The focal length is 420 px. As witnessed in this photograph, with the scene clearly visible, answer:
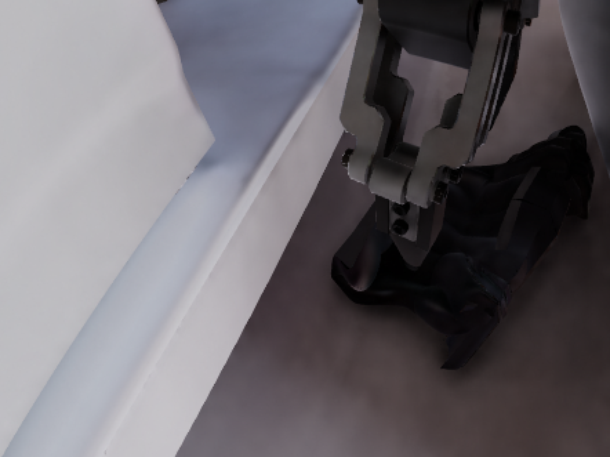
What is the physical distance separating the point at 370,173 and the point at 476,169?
0.146m

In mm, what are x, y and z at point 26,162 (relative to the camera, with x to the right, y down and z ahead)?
(-65, -15, 83)

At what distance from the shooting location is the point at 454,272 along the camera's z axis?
174 millimetres

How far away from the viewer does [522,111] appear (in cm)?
27.8

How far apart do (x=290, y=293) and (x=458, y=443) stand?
0.392 ft

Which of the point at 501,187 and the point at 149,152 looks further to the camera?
the point at 501,187

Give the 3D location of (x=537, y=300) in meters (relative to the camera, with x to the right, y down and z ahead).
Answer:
(0.118, 0.038, 0.189)

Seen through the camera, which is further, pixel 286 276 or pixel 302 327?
pixel 286 276

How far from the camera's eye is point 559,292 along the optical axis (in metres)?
0.188

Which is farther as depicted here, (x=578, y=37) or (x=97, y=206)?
(x=578, y=37)

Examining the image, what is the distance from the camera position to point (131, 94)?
0.110 m

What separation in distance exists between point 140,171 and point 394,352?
142mm

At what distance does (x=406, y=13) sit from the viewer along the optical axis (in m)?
0.089

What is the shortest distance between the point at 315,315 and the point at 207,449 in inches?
3.48

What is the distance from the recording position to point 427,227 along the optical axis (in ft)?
0.412

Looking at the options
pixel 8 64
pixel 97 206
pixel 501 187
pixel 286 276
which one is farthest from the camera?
pixel 286 276

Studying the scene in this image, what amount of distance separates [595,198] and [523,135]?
0.232 ft

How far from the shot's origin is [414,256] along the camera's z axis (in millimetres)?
158

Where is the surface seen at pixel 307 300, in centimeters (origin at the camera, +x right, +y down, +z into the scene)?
(0.1, 3.9, 22.6)

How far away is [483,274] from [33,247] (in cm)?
15.9

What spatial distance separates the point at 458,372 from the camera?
179mm

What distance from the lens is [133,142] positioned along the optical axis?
0.382 ft

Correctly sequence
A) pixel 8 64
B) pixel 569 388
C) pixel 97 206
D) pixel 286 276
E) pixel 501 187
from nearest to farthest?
pixel 8 64 < pixel 97 206 < pixel 569 388 < pixel 501 187 < pixel 286 276
